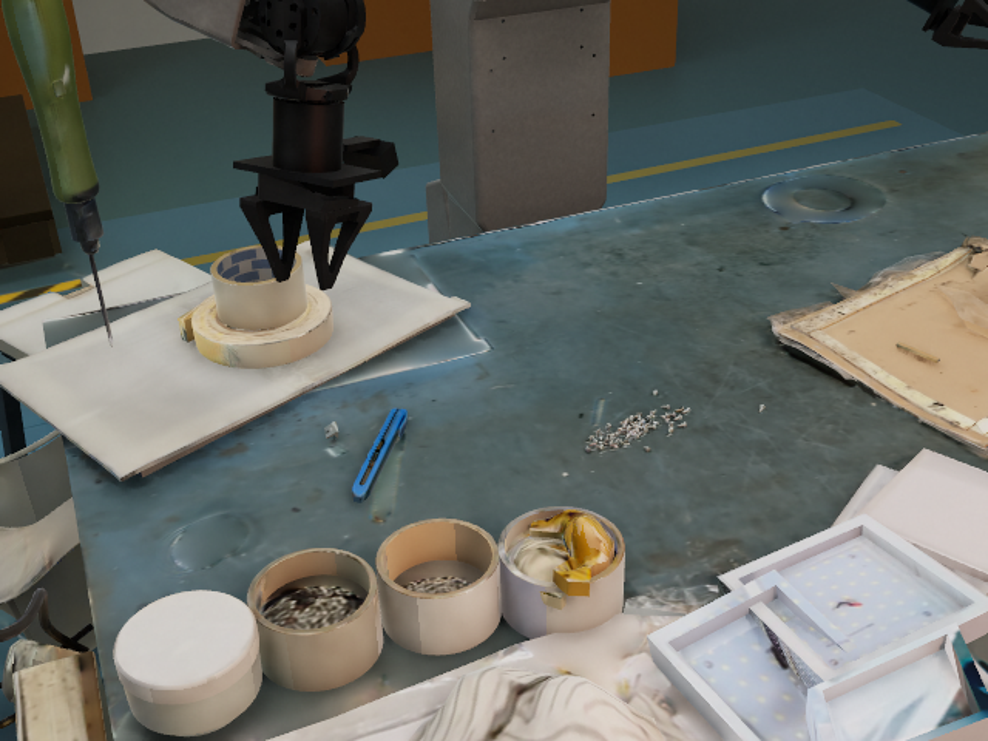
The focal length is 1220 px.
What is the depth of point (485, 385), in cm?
113.1
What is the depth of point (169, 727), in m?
0.76
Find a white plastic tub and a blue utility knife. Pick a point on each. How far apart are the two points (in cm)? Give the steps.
White plastic tub: pixel (232, 697), depth ~ 76.5 cm
Blue utility knife: pixel (395, 428), depth ~ 105.6 cm
Offset in the image plane ~ 17.4 cm
Depth offset = 105.6 - 76.5 = 29.1 cm
Distance = sqrt(offset in the image plane**2 + depth offset**2) = sqrt(17.4**2 + 29.1**2) = 33.9 cm
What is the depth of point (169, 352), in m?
1.16
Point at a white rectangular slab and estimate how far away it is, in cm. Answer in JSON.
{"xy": [127, 388], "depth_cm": 111.0}
